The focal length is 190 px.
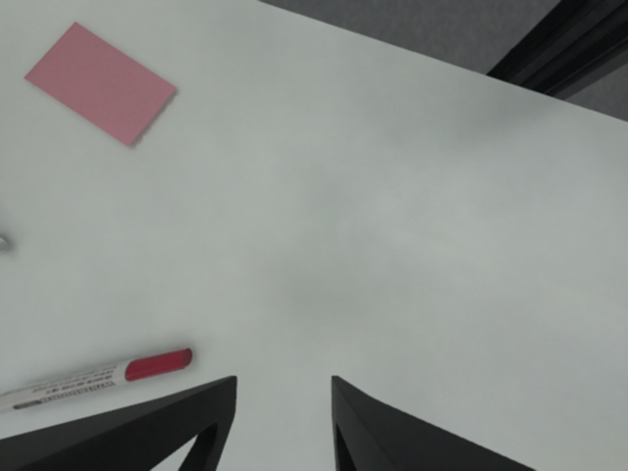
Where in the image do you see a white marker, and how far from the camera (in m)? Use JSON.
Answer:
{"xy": [91, 378], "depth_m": 0.150}

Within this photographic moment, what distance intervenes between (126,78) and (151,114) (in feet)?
0.153

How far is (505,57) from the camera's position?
29.8 cm

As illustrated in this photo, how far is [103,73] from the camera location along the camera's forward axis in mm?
185

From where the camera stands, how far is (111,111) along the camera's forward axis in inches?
7.16

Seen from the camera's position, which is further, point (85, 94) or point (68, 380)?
point (85, 94)

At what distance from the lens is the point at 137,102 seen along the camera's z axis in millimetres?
184

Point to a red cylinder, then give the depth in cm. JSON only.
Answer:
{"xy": [137, 365], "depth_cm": 15.3}

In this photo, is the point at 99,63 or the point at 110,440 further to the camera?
the point at 99,63

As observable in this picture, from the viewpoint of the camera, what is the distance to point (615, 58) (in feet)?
0.746

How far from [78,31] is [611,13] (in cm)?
57.6

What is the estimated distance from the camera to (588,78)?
10.39 inches

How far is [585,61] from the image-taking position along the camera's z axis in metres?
0.232

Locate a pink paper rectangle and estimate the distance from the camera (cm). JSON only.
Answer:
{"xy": [100, 67], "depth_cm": 18.5}

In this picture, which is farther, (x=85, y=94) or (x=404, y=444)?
(x=85, y=94)

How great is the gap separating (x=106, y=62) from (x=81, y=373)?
11.30 inches

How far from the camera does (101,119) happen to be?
0.593 ft

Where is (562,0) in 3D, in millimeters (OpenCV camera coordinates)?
(307, -290, 231)

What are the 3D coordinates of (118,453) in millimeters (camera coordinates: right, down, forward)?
(-32, 36, 31)
